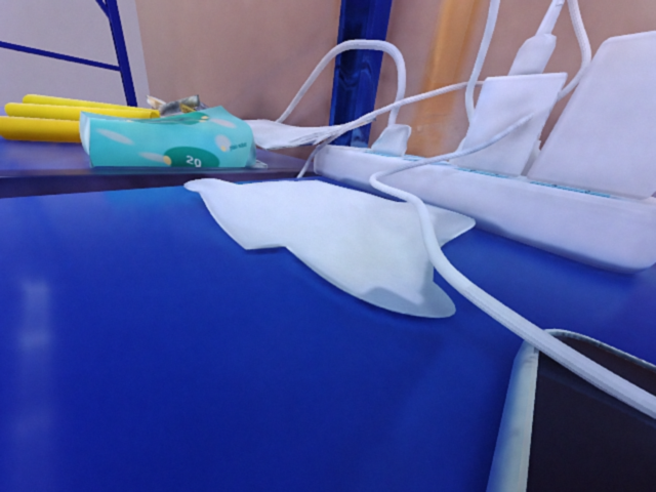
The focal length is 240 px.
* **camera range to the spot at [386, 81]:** 0.273 m
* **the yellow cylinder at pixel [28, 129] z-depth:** 0.232 m
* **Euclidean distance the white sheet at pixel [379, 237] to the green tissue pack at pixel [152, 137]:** 0.195 m
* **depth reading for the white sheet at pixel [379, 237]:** 0.108 m
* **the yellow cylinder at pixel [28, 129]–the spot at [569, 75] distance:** 0.482 m
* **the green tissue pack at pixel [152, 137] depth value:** 0.185 m
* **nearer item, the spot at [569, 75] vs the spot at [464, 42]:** the spot at [569, 75]
